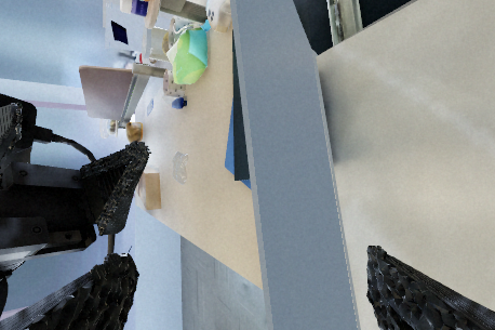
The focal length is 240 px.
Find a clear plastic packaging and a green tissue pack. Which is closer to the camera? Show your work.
Clear plastic packaging: at (178, 165), depth ≈ 79.3 cm
Green tissue pack: at (185, 66), depth ≈ 63.1 cm
Comparison: 63.1 < 79.3
Answer: green tissue pack
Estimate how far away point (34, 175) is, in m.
0.19
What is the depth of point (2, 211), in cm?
16.1
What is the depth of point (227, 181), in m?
0.52
